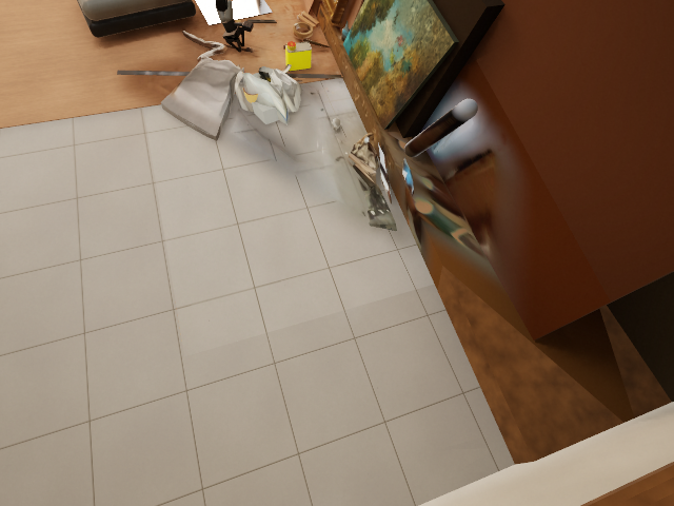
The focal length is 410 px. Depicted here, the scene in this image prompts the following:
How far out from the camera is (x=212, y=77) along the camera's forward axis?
5.926 feet

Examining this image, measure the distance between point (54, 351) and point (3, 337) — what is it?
16.6 centimetres

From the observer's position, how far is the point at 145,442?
1.15m

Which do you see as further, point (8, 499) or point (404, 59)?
point (404, 59)

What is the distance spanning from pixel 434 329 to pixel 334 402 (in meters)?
0.41

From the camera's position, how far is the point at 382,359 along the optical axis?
131.2 centimetres

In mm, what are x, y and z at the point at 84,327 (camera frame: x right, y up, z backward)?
(-798, -235, -1284)

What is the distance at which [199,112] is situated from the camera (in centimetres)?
173.3

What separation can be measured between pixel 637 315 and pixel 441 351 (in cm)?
61.9

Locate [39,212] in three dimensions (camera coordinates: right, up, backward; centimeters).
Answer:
(-107.5, 14.7, -146.6)

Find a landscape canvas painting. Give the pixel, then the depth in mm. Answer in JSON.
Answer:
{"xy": [409, 46], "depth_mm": 1550}

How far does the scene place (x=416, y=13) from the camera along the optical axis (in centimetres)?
151.1

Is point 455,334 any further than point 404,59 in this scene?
No

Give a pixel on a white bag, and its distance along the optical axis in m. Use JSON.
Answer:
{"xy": [283, 101], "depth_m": 1.703}

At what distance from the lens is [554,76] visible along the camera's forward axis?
1.16 metres

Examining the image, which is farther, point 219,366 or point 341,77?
point 341,77

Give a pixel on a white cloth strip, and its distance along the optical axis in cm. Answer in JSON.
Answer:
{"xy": [218, 45], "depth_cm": 195.3}

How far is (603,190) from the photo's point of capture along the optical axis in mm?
1069

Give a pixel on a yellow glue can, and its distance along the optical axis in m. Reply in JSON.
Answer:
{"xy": [292, 58], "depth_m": 1.877}

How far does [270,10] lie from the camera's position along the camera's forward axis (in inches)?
84.56

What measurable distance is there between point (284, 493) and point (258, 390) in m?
0.29
